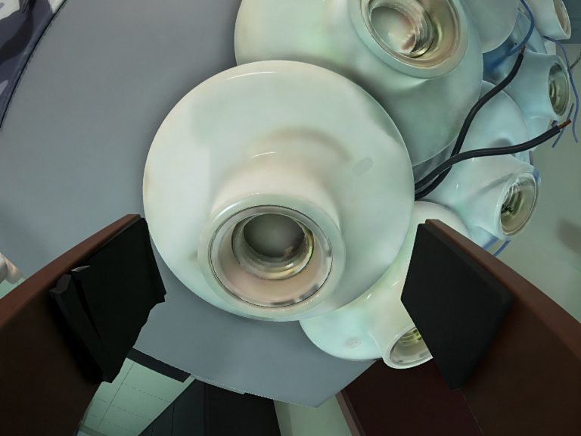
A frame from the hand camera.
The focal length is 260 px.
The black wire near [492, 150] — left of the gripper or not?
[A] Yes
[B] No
B
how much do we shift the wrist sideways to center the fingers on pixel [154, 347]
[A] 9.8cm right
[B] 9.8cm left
B
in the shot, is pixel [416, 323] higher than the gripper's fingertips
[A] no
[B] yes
A
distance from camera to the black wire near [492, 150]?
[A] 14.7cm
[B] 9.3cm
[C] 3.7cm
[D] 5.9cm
B
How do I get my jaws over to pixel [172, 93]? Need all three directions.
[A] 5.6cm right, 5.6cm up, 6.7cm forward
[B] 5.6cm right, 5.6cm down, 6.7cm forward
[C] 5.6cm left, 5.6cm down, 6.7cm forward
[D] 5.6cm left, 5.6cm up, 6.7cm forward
D
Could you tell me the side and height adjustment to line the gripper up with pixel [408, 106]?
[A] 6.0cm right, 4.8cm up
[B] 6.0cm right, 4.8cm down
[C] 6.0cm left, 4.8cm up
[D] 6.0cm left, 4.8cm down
A
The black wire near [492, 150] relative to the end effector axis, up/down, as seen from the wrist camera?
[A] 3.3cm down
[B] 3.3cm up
B
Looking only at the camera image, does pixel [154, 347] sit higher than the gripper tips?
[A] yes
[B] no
B
